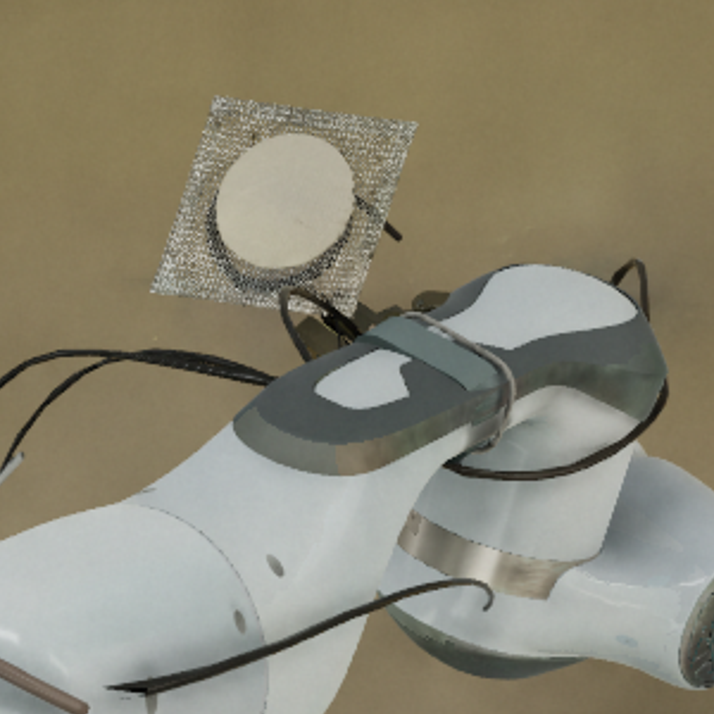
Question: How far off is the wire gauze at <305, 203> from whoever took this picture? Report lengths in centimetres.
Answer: 128.8 centimetres

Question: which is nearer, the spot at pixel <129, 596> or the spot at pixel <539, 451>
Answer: The spot at pixel <129, 596>

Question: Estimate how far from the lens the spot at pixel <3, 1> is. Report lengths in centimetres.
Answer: 167.2 centimetres

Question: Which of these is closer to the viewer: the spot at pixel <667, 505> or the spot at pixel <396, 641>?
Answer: The spot at pixel <667, 505>

